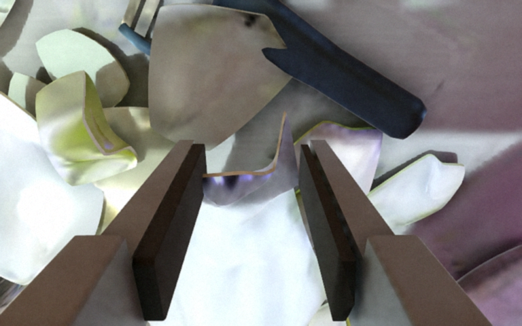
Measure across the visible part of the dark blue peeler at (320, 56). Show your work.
Actual size ≈ 1.9 cm
Edge pixels: (302, 82), (331, 41)
Apparent size = sqrt((331 - 302)^2 + (82 - 41)^2) = 50 px
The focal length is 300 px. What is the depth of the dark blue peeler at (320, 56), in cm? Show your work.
Distance = focal length * actual size / apparent size = 300 * 1.9 / 50 = 11.4 cm
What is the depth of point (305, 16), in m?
0.129
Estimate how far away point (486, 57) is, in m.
0.133
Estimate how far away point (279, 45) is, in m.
0.118
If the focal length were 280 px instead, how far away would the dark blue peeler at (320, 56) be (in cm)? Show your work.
Distance = focal length * actual size / apparent size = 280 * 1.9 / 50 = 10.6 cm
